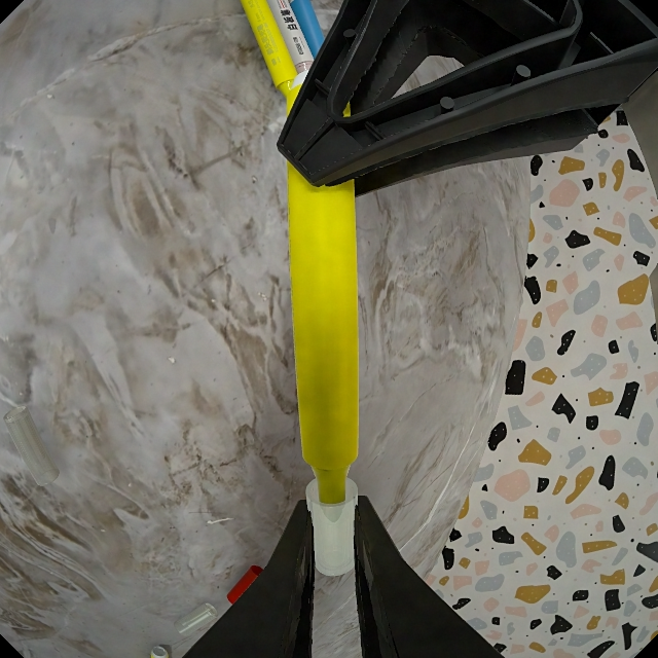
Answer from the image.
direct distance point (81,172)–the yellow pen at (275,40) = 12.8 cm.
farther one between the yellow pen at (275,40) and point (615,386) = Point (615,386).
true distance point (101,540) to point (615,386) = 57.5 cm.
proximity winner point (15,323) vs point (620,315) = Point (15,323).
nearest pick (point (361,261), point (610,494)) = Point (361,261).
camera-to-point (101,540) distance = 11.6 cm.
